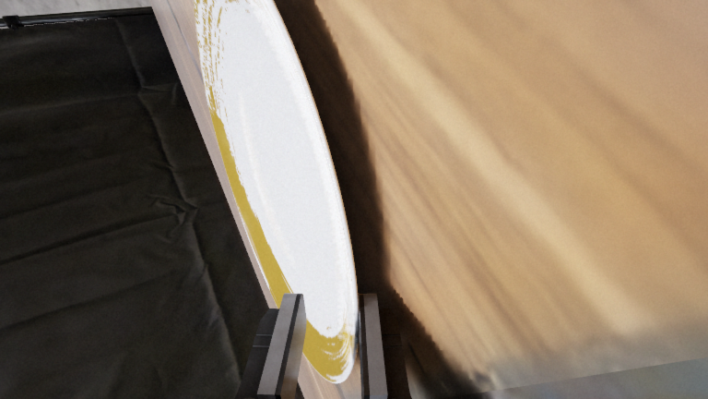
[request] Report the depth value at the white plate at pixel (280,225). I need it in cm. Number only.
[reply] 24.6
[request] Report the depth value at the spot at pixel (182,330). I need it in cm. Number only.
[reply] 47.3
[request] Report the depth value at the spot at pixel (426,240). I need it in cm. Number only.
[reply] 9.2
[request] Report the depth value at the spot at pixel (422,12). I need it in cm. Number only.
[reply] 6.9
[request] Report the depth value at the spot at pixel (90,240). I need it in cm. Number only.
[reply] 51.6
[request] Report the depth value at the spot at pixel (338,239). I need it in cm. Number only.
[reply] 13.4
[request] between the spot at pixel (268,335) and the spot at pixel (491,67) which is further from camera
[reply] spot at pixel (268,335)
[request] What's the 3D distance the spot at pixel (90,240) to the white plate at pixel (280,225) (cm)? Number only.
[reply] 47.2
